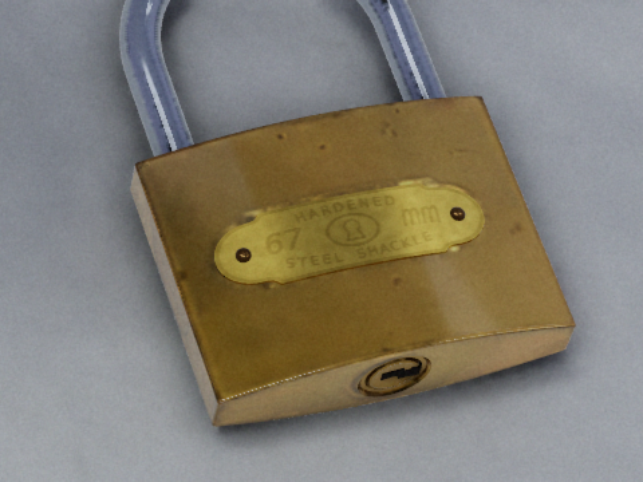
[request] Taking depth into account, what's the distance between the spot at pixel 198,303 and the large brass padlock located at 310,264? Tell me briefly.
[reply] Looks like 2.1 centimeters.
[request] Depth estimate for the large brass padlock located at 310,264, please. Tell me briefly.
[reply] That's 58.2 centimeters.
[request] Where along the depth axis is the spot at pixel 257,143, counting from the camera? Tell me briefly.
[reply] I'd estimate 59.5 centimeters.
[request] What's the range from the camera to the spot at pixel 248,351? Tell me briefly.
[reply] 57.5 centimeters or so.
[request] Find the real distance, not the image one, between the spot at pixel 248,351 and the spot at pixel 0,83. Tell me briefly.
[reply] 7.7 centimeters or so.
